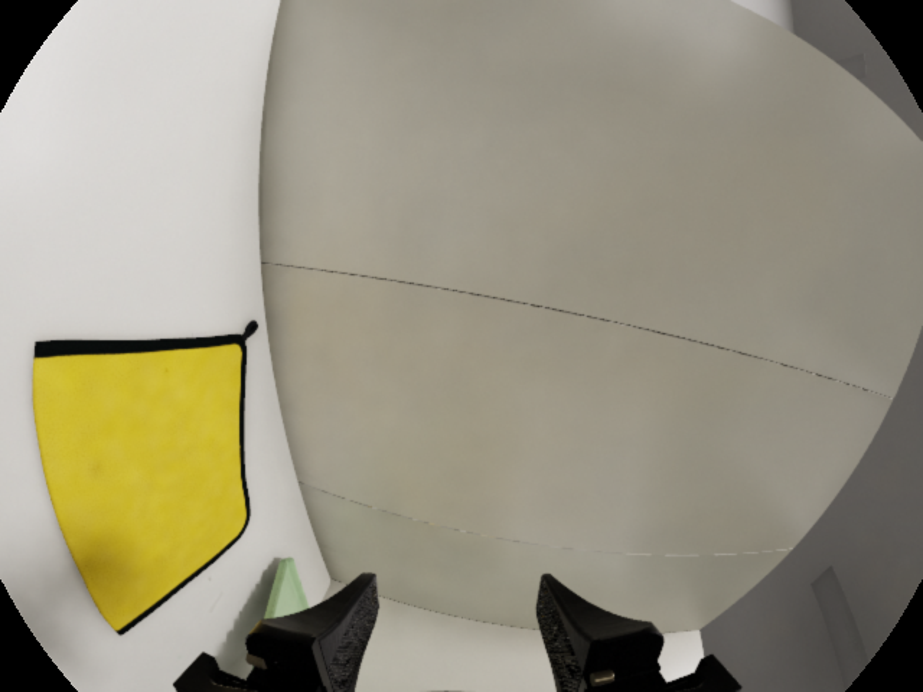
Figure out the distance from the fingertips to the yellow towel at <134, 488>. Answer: The gap is 32.9 centimeters.
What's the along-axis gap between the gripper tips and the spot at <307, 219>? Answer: 23.2 centimeters in the pointing direction.
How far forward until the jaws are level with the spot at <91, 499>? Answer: It's 3.5 centimeters.
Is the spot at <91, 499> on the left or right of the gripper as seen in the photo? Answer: Confirmed: left.
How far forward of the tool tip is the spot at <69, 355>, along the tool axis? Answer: 1.6 centimeters.
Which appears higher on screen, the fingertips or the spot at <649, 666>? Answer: In the picture, the fingertips appear higher than the spot at <649, 666>.
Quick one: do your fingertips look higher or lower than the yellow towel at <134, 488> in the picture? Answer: In the picture, the fingertips appear lower than the yellow towel at <134, 488>.
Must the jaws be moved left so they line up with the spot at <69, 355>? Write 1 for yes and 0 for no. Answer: 1
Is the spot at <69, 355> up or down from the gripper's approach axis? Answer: Move the gripper up.
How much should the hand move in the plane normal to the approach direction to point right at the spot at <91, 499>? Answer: Go 32.3 centimeters left and 2.0 centimeters down.
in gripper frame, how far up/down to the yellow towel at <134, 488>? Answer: Go 2.1 centimeters down.
